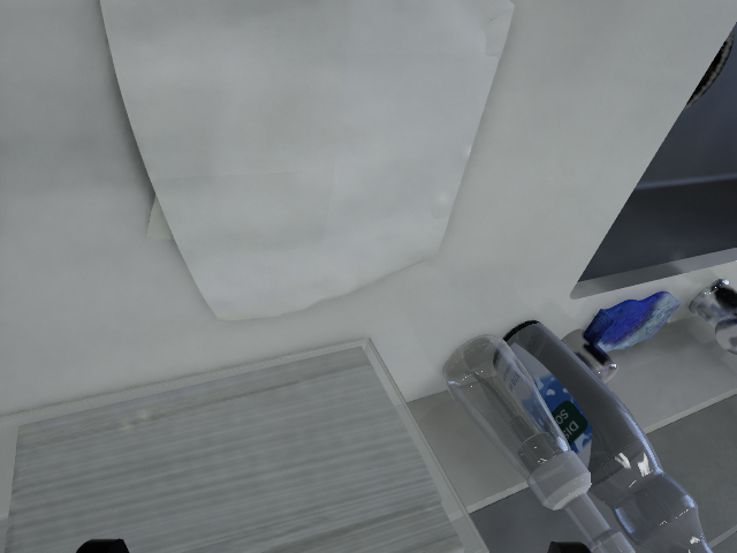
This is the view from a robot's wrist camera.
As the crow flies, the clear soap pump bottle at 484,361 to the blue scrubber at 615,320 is 18 centimeters.
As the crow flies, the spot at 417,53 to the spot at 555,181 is 16 centimeters.
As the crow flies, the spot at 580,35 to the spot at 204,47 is 19 centimeters.
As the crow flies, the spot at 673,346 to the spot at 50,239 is 64 centimeters.
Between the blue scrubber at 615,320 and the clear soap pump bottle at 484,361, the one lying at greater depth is the blue scrubber.
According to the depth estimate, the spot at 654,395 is 51 centimeters from the camera.
